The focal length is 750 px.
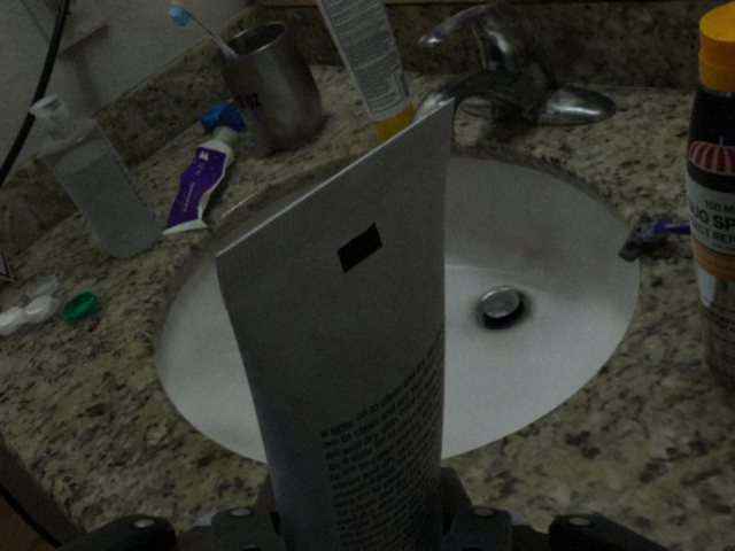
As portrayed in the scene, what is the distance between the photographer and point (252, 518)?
5.99 inches

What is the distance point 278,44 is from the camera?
2.412 ft

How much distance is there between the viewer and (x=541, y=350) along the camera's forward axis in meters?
0.657

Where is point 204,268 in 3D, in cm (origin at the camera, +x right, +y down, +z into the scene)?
(-16.0, -0.7, 74.2)

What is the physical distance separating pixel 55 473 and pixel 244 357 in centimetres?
47.9

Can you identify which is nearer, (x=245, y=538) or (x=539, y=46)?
(x=245, y=538)

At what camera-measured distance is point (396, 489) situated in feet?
0.508

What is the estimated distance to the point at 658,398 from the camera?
1.334 ft

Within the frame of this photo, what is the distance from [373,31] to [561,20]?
0.538ft

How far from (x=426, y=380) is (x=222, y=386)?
1.776 feet

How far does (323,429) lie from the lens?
0.134 metres

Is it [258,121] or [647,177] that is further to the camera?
[258,121]

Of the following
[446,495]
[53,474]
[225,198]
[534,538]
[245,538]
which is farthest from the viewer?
[225,198]

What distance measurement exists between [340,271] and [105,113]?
2.678ft

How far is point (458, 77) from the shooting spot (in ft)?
1.992

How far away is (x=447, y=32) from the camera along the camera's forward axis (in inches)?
22.61

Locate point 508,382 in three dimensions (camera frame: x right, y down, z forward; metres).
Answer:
(0.119, 0.090, 0.635)

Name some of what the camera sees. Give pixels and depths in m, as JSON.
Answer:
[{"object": "white tube", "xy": [309, 310], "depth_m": 0.122}, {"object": "translucent bottle", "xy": [94, 173], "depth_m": 0.681}, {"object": "metal cup", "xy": [261, 90], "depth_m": 0.747}, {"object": "chrome faucet", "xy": [507, 38], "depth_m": 0.615}]
